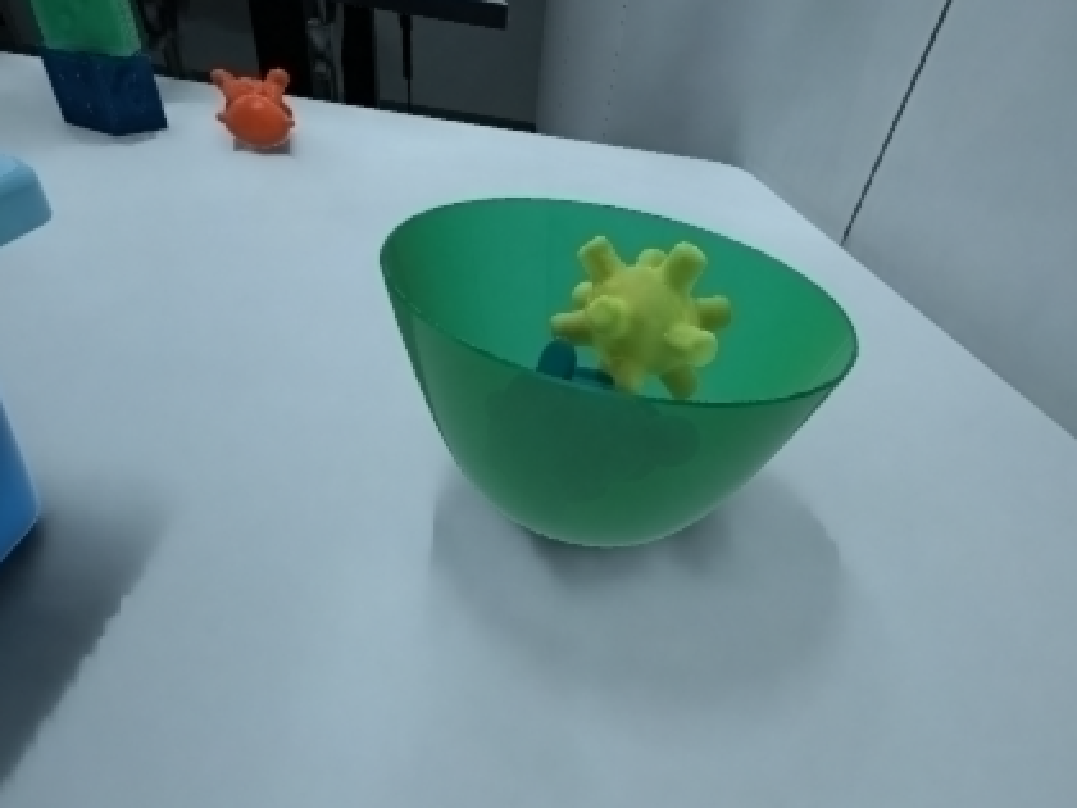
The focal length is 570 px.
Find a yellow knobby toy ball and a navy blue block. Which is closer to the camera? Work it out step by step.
Yellow knobby toy ball: pixel (642, 339), depth: about 20.9 cm
Navy blue block: pixel (93, 80), depth: about 45.6 cm
Comparison: 20.9 < 45.6
Closer to the camera: yellow knobby toy ball
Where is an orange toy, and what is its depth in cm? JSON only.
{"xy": [265, 124], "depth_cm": 49.9}
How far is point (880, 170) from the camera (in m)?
0.515
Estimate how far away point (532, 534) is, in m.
0.211
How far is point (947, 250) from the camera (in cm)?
43.6
